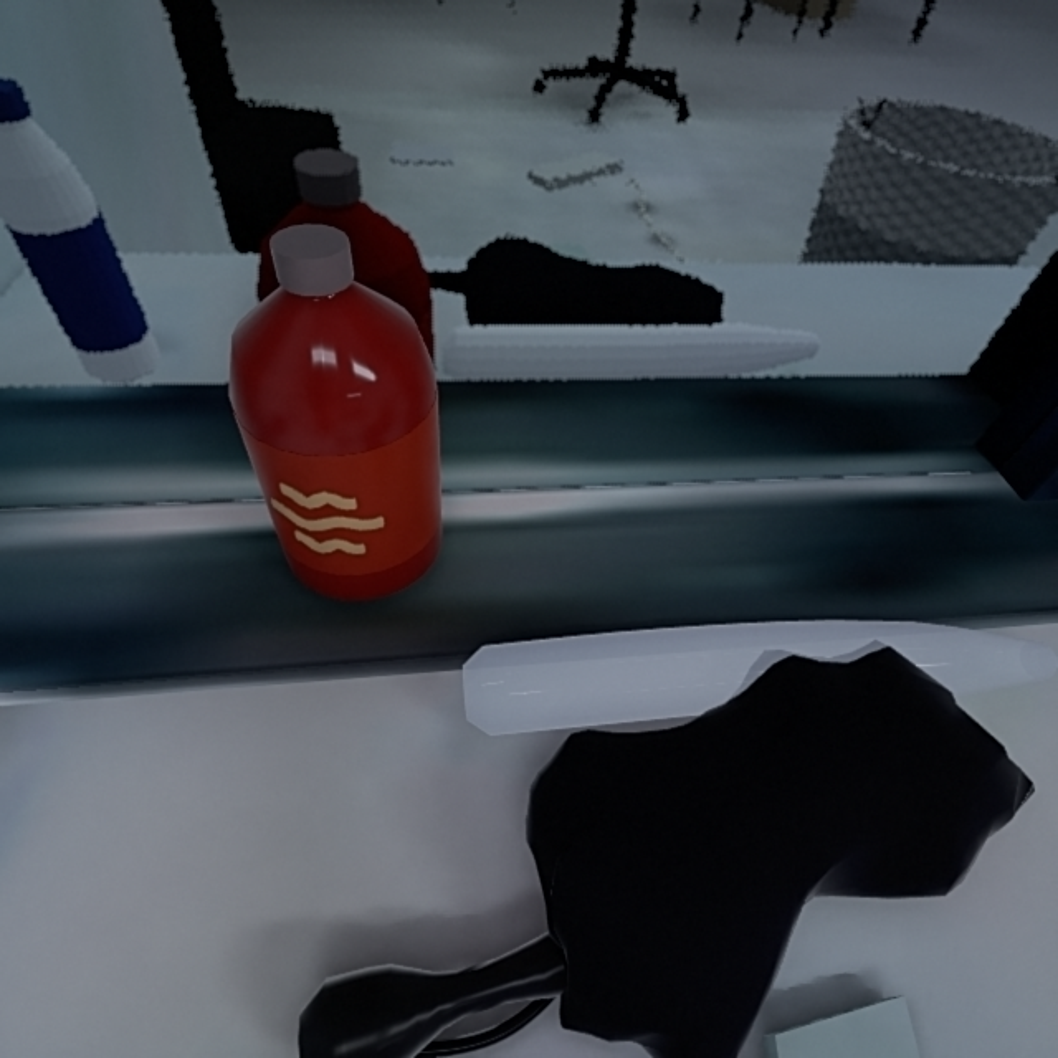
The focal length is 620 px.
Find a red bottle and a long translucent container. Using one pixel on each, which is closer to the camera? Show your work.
Red bottle: at (341, 387), depth ≈ 26.9 cm
Long translucent container: at (541, 700), depth ≈ 32.4 cm
Comparison: 26.9 < 32.4
Answer: red bottle
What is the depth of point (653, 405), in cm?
41.2
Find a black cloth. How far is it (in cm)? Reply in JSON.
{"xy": [748, 784], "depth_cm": 28.7}
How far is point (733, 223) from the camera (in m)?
0.324
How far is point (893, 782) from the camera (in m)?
0.287
